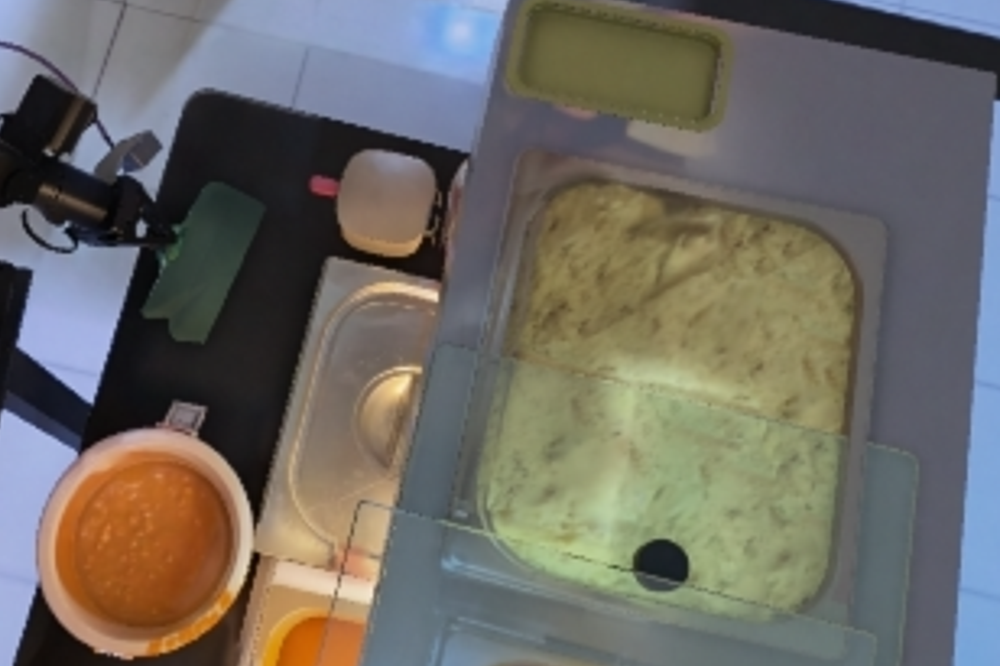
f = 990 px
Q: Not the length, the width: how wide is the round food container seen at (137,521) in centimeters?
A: 22.2 cm
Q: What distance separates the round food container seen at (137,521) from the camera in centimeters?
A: 105.9 cm
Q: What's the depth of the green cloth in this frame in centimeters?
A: 115.9 cm
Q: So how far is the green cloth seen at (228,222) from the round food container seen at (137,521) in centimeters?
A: 35.7 cm
